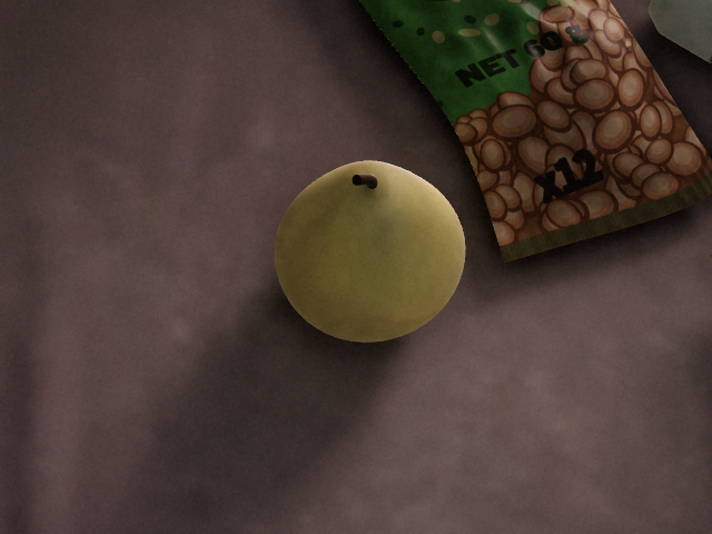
What depth would a depth sensor at the camera report for the yellow pear at 386,263, in centimetres?
Answer:
Around 102.9 cm.
Guess how far the spot at 0,515 is from the lens. [centimetres]
Answer:
Around 103.3 cm.
I'm wondering how far the yellow pear at 386,263 is from the spot at 385,176. [centimetres]
Answer:
Around 3.3 cm.
Tell me the distance from the camera to the spot at 49,343. [centimetres]
Answer:
Around 106.9 cm.
